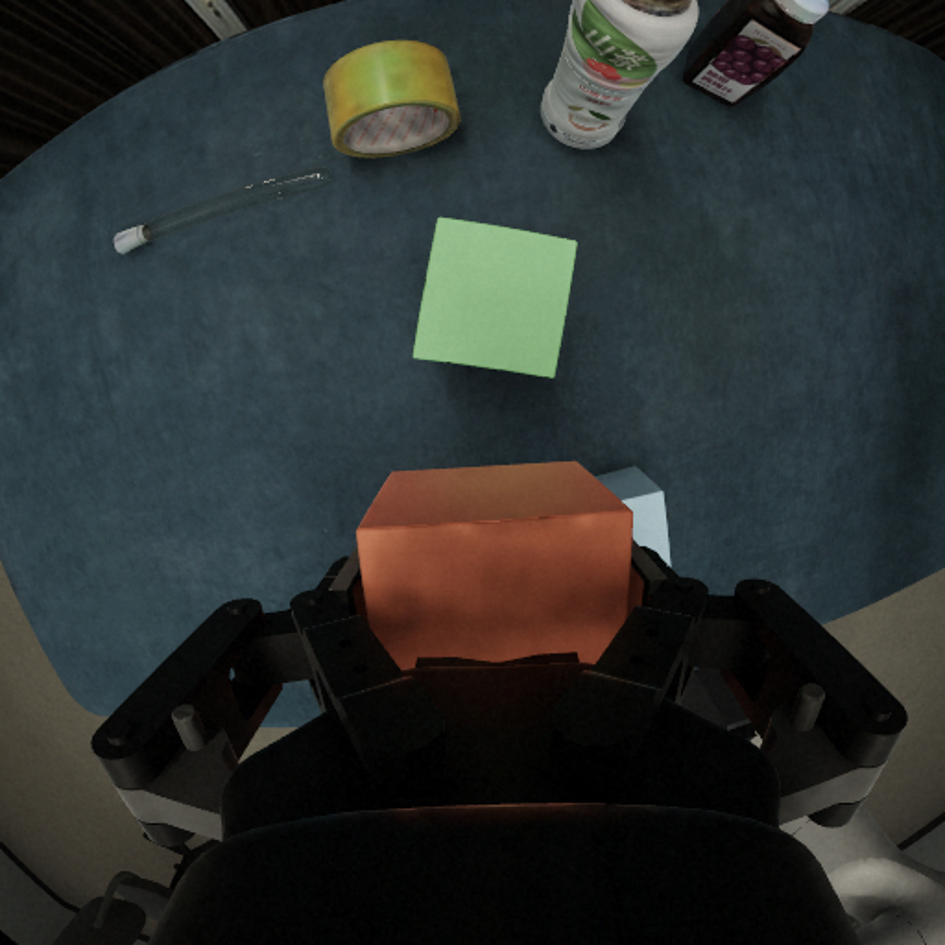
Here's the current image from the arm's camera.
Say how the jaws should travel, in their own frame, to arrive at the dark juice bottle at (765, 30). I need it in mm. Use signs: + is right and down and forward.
(+186, -310, +113)
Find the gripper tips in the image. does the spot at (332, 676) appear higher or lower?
lower
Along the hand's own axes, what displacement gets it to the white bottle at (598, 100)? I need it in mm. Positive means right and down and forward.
(+68, -236, +142)
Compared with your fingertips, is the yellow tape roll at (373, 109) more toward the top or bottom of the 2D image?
top
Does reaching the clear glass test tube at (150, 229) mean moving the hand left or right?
left
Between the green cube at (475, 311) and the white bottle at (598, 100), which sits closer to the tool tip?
green cube
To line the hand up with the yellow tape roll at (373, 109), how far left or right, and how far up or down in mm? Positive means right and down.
(-72, -226)
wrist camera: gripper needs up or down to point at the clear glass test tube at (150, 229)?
up
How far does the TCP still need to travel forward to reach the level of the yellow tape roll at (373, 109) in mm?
136
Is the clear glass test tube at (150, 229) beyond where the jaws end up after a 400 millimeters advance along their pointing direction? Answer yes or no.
no
